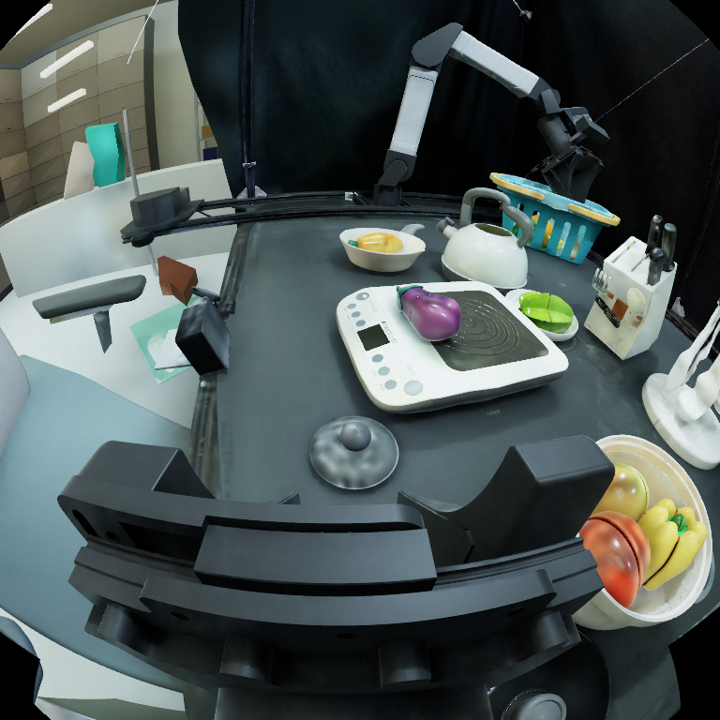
Input: Which is closer: the teal basket at pixel 574,219, the round lid at pixel 368,450?
A. the round lid
B. the teal basket
Output: A
Input: Any idea how far the yellow food at pixel 687,527 is from the round lid at pixel 368,450?
A. 21 centimeters
B. 15 centimeters
Output: A
Input: Would the spot at pixel 232,200 be more than 110 centimeters from the camera in this shot?
A. No
B. Yes
Output: A
Input: What is the distance between the camera and the spot at pixel 326,5?
A. 73 centimeters
B. 43 centimeters
Output: B
Input: What is the distance between the camera and the toy frying pan at pixel 399,261?
A. 40 centimeters
B. 18 centimeters
Output: A
Input: Can you tell me whether the spot at pixel 415,295 or the yellow food at pixel 687,527 is closer to the camera?
A. the spot at pixel 415,295
B. the yellow food at pixel 687,527
Output: B
